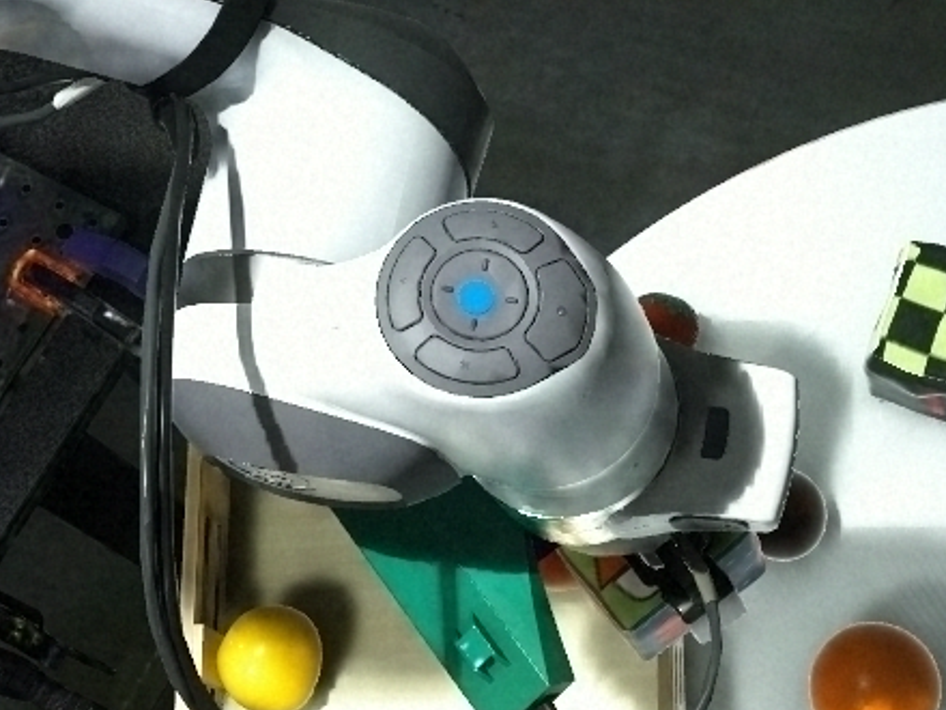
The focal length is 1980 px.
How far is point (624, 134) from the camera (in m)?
2.062
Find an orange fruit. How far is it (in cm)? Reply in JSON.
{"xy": [899, 693], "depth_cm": 105.0}
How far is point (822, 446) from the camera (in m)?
1.168
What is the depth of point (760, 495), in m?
0.771
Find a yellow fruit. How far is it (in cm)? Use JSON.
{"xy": [254, 650], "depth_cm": 110.7}
